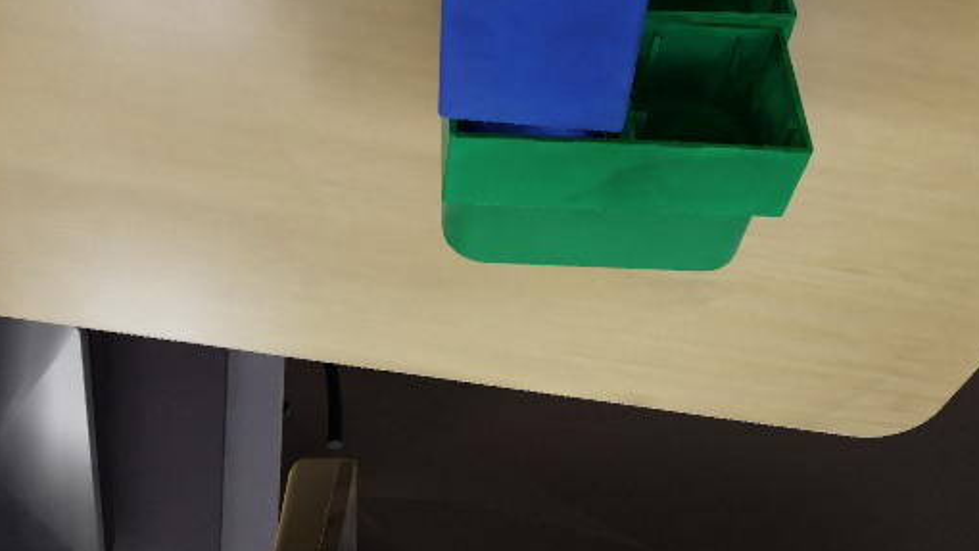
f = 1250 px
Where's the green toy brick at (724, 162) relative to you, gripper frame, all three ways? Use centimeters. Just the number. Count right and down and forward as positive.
(+1.5, -3.6, +5.7)

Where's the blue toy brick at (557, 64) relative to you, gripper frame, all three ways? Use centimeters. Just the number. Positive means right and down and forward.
(-1.5, -5.4, +4.1)

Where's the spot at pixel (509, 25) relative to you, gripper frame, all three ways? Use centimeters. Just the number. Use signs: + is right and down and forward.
(-2.3, -6.1, +3.7)

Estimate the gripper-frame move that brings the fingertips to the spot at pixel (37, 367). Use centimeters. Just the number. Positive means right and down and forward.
(-18.5, +8.0, +27.5)

